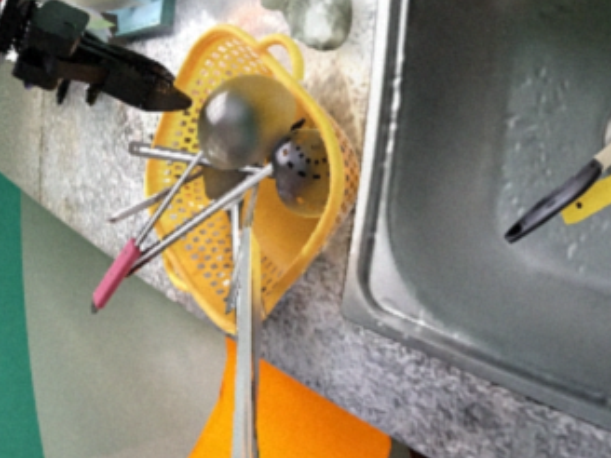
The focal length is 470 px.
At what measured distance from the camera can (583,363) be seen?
0.940ft

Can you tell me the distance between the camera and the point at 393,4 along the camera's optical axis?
0.35m

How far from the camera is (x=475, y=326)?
34.1 centimetres

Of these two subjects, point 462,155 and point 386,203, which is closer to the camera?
point 386,203

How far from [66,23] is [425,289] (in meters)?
0.38

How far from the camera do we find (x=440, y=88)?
0.38 m

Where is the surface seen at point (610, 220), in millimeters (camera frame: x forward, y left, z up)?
(387, -290, 7)

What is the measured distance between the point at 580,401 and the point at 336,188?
22.0cm

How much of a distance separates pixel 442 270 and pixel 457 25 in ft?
0.71

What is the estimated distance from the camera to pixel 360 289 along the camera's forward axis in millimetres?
397

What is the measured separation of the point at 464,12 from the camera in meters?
0.39

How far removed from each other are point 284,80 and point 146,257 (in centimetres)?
25.5

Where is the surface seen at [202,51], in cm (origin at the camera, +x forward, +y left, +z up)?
(40.5, 9.3, 16.4)

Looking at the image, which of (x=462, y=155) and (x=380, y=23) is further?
(x=462, y=155)

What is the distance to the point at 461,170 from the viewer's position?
17.06 inches

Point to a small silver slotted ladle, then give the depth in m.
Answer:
[295,187], 0.359 m

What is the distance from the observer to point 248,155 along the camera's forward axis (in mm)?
382
